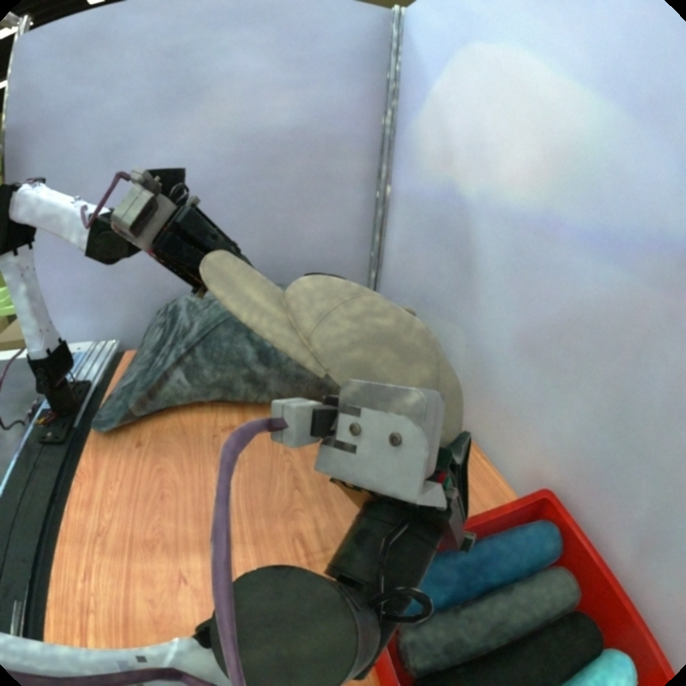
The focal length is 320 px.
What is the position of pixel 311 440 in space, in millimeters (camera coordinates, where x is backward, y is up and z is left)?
(-135, -42, 13)

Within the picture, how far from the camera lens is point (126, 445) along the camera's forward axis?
1.505ft

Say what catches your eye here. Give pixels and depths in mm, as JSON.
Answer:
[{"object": "beige cap", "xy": [315, 305], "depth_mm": 226}]

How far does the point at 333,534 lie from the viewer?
379mm

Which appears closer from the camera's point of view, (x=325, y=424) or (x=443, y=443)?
(x=325, y=424)

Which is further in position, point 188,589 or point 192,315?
point 192,315

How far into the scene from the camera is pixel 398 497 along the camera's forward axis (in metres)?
0.116

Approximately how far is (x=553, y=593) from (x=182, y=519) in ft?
1.564

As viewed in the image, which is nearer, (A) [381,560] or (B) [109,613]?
(A) [381,560]

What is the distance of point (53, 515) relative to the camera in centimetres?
30.9

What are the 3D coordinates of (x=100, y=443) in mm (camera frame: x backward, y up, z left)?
(-447, -180, 434)

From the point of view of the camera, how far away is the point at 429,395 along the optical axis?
125 millimetres

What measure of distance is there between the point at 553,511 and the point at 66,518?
0.688 m

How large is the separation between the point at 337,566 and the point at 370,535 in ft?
0.088

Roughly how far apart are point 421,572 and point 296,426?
0.118m

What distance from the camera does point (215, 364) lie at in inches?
21.98

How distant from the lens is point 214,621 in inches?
3.25

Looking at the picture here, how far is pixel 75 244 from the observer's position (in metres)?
0.324
